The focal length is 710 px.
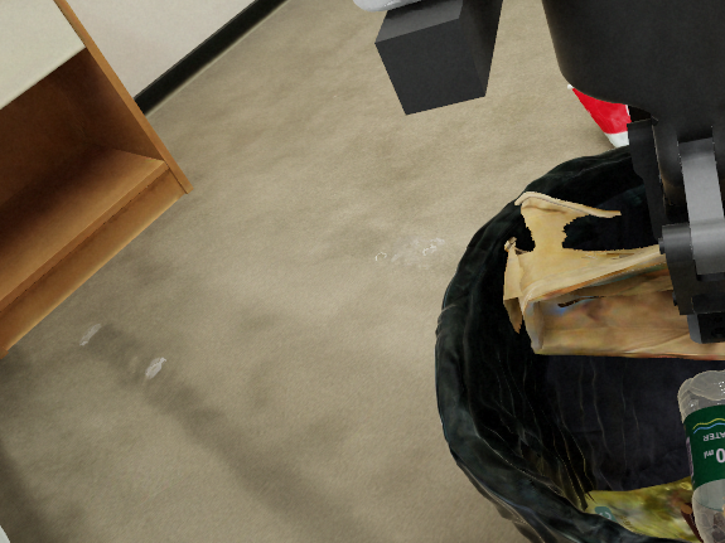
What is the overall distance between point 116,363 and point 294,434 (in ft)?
1.094

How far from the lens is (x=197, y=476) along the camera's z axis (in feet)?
2.459

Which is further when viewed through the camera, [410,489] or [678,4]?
[410,489]

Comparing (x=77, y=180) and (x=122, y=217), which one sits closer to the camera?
(x=122, y=217)

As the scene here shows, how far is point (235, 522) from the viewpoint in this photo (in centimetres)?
68.9

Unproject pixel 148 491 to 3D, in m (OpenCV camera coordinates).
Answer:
(-0.229, 0.236, 0.762)

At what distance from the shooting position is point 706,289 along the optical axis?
22.6 cm

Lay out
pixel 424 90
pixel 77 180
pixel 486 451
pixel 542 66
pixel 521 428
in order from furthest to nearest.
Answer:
pixel 77 180
pixel 542 66
pixel 521 428
pixel 486 451
pixel 424 90

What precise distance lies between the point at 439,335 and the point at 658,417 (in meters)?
0.258

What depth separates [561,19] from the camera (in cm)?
20.8

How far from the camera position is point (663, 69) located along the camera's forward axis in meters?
0.197

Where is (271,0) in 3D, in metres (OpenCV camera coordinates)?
(-0.212, -0.633, 1.666)

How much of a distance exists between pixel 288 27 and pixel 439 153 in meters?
0.747

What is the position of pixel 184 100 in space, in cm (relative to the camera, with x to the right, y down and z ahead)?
(-37.8, -36.5, 151.8)

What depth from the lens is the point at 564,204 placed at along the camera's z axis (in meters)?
0.338

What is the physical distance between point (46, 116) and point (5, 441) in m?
0.673

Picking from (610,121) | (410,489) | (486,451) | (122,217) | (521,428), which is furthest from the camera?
(122,217)

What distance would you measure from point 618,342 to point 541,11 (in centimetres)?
97.2

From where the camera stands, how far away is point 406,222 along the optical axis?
91.6 cm

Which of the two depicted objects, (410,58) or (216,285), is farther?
(216,285)

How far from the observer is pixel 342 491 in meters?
0.665

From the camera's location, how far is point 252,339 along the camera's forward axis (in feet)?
2.860

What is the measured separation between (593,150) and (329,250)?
35.2cm
